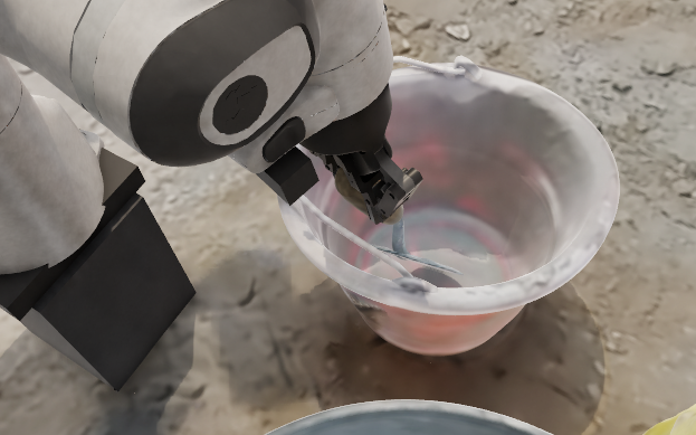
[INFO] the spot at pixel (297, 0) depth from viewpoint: 35 cm
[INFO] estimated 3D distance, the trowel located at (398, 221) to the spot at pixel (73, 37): 40 cm
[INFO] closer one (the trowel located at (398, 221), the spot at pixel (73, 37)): The spot at pixel (73, 37)
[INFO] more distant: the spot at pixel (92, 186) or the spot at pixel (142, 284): The spot at pixel (142, 284)
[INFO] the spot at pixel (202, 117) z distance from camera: 34 cm
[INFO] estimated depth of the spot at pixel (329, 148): 49 cm
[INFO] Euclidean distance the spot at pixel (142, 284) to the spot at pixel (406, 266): 29 cm
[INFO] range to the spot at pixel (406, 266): 86 cm
